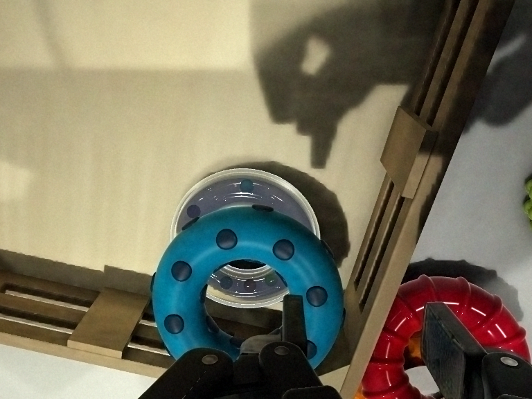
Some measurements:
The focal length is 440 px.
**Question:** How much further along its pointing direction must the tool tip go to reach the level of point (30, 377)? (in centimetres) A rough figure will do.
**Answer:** 12 centimetres

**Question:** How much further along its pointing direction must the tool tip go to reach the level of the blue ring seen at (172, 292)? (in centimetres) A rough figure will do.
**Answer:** 4 centimetres

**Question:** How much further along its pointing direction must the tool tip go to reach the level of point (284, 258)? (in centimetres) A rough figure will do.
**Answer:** 4 centimetres

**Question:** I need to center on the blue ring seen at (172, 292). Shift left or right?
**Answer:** left

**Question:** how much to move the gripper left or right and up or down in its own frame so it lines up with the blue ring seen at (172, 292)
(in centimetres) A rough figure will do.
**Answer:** left: 8 centimetres, down: 1 centimetre

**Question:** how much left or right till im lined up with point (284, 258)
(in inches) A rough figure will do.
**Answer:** 1 inch to the left

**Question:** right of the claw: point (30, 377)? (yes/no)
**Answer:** no

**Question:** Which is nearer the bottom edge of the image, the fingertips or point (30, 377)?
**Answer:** point (30, 377)

